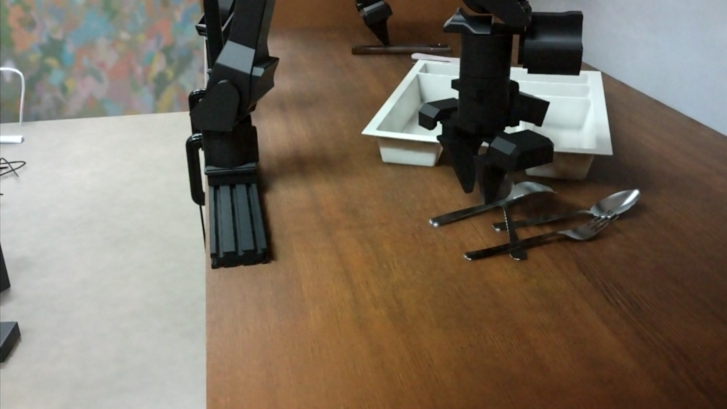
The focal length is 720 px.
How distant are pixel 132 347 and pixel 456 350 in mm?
1431

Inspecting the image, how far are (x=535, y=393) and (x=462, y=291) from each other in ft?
0.525

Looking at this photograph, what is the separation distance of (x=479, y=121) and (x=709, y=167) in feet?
1.369

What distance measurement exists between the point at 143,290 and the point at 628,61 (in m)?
1.463

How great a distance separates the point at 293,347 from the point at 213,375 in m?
0.074

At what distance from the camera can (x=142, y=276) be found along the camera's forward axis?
2.193 metres

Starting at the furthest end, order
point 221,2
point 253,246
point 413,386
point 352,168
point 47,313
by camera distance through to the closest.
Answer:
point 47,313 → point 221,2 → point 352,168 → point 253,246 → point 413,386

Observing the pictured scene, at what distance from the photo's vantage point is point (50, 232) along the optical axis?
2.460 meters

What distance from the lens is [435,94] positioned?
1.293 meters

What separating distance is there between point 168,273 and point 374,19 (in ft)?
3.633

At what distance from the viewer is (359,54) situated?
1.625 metres

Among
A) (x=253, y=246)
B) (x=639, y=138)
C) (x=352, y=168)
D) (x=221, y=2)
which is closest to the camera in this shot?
(x=253, y=246)

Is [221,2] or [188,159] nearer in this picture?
[188,159]

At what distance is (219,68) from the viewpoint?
84.6cm

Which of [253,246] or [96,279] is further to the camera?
[96,279]

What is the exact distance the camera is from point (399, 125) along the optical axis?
1.143 m

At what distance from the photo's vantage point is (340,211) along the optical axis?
0.893 meters

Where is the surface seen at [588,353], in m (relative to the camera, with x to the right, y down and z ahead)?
(0.197, 0.130, 0.633)

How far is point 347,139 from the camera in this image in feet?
3.701

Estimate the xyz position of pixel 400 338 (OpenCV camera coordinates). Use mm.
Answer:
(33, 121, 653)

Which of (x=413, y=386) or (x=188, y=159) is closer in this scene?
(x=413, y=386)

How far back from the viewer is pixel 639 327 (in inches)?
26.30

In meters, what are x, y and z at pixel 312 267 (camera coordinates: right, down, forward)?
(-0.054, 0.067, 0.770)
